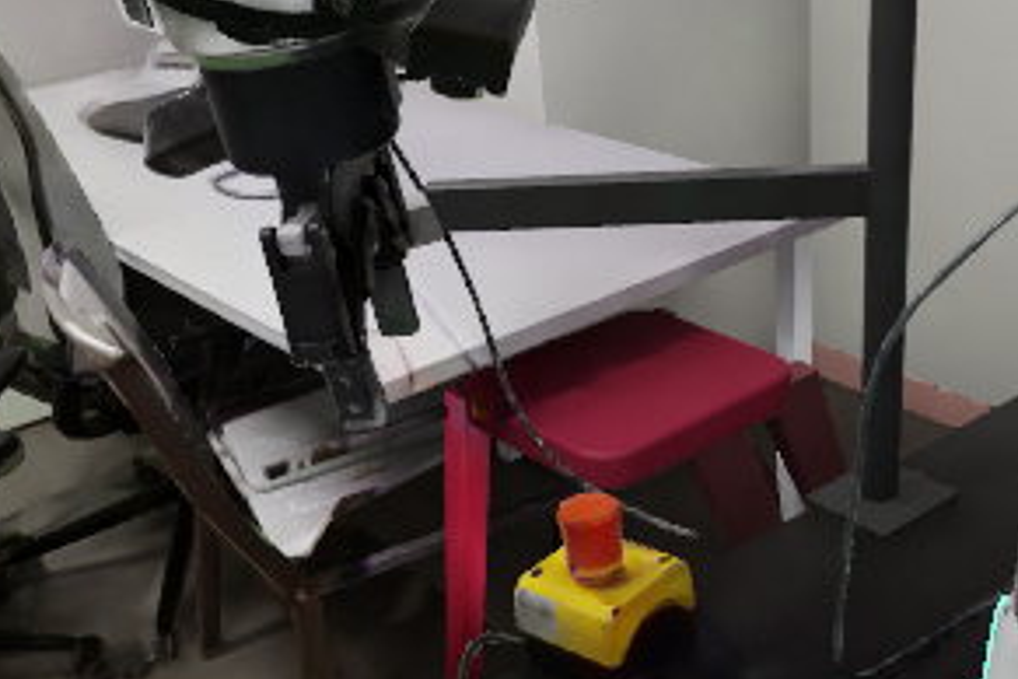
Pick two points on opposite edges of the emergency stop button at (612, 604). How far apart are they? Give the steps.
Actual span ≈ 10.5 cm
Edges: (540, 563), (692, 650)
Apparent span = √((692 - 540)² + (650 - 563)²) = 175 px
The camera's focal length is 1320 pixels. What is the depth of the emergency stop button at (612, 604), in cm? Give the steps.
Depth = focal length · actual span / apparent span = 1320 · 10.5 / 175 = 79.2 cm
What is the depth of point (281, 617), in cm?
230.6
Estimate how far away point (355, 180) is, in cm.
57.5
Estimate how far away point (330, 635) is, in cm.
225.3
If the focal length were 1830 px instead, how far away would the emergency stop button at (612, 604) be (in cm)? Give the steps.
Depth = focal length · actual span / apparent span = 1830 · 10.5 / 175 = 109.8 cm
